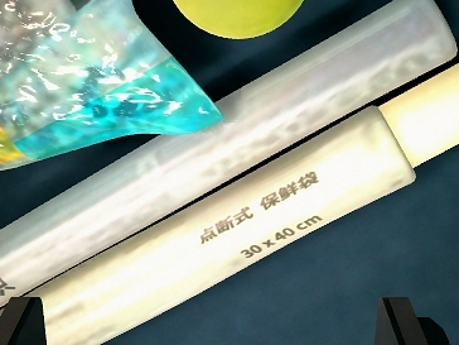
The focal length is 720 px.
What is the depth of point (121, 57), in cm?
32.4
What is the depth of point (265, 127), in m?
0.349
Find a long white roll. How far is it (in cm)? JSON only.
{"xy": [323, 171], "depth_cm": 36.0}
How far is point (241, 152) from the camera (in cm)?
35.4
